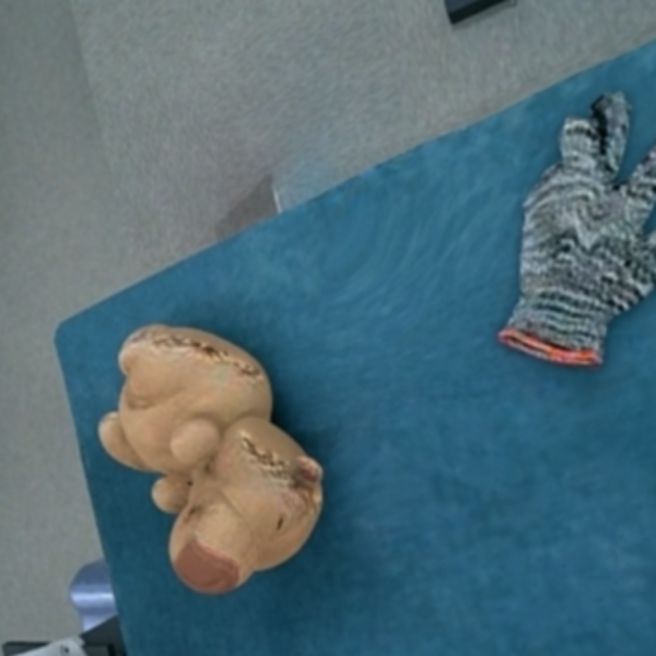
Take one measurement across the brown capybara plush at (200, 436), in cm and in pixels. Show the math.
Real size ≈ 22.4 cm
Endpoints: (139, 329), (274, 564)
Size in the image = sqrt((274 - 139)^2 + (564 - 329)^2) = 271 px
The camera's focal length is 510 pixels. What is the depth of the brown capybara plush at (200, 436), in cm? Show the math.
Depth = focal length * real size / size in the image = 510 * 22.4 / 271 = 42.2 cm
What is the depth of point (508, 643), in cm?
42.0
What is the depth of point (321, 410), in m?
0.48
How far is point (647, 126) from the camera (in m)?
0.36
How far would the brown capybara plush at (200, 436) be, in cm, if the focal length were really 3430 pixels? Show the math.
Depth = focal length * real size / size in the image = 3430 * 22.4 / 271 = 283.5 cm
